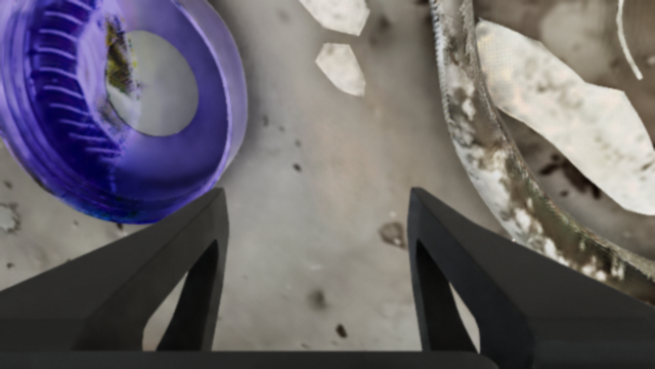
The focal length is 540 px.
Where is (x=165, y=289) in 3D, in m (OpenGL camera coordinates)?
(-0.029, -0.019, -0.095)

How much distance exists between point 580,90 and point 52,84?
0.725 feet

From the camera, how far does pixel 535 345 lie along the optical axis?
66 mm

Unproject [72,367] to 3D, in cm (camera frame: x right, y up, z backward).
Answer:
(-3.0, -2.1, -6.2)

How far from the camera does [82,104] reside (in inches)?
9.60

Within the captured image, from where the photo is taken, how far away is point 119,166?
252mm

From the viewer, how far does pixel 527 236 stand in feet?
0.632

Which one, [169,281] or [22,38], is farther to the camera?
[22,38]

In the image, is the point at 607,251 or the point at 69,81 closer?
the point at 607,251

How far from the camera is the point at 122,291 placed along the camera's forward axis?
0.077 meters

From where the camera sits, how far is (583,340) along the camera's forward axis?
0.214 feet

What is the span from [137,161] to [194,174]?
0.029 metres

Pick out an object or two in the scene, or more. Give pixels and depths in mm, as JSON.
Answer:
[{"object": "long white shard", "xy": [537, 85], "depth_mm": 198}, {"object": "small white flake", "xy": [349, 69], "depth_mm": 212}]

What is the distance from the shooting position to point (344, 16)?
204 millimetres

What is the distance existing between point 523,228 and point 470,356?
0.139 meters

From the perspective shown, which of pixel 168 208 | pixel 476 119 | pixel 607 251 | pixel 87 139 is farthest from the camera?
pixel 87 139

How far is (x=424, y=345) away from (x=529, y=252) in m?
0.045

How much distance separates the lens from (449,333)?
0.121m
